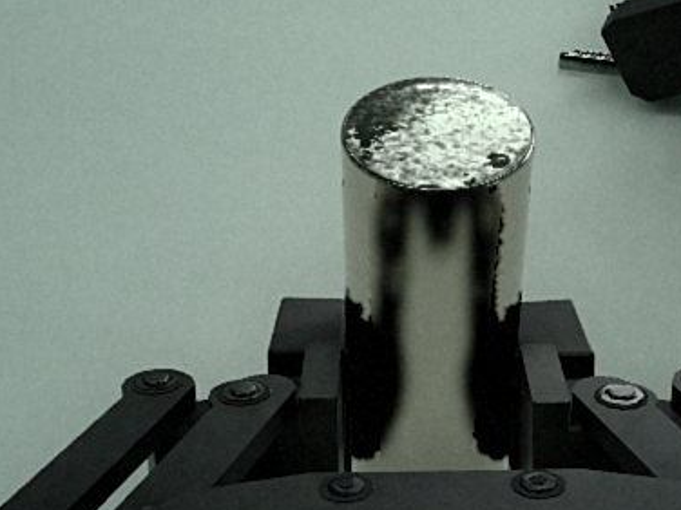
Operator: Give the depth of pixel (x=122, y=82) relative to the camera.
Robot: approx. 10.1 inches
Operator: Give the depth of the cotter pin at (x=576, y=56) relative to the camera.
Robot: approx. 10.0 inches
Operator: Give the depth of the thick silver metal pin at (x=442, y=169) relative to the camera.
Robot: approx. 5.1 inches
